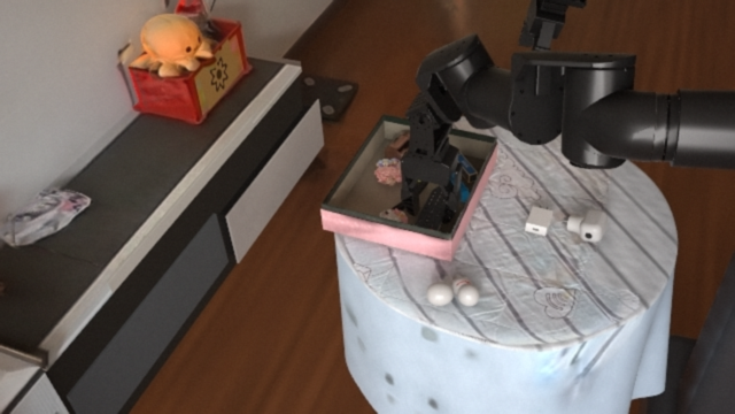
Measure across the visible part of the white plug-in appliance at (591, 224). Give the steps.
Physical size ≈ 6.0 cm
Edge pixels: (573, 215), (605, 231)
Size in the image = √((605 − 573)² + (231 − 215)²) = 36 px
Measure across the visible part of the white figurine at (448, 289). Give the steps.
Physical size ≈ 8.2 cm
Edge pixels: (426, 289), (478, 289)
Size in the image = 478 − 426 = 52 px
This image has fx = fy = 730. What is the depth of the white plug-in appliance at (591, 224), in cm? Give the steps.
Depth = focal length × physical size / size in the image = 730 × 6.0 / 36 = 121.7 cm
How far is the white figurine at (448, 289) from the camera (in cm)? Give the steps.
Depth = focal length × physical size / size in the image = 730 × 8.2 / 52 = 115.1 cm
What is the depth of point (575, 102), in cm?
82.9
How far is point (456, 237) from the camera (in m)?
1.234
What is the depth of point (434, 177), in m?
1.203
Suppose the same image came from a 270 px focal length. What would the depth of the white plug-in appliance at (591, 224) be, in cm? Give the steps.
Depth = focal length × physical size / size in the image = 270 × 6.0 / 36 = 45.0 cm
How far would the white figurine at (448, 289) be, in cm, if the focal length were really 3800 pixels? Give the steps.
Depth = focal length × physical size / size in the image = 3800 × 8.2 / 52 = 599.2 cm
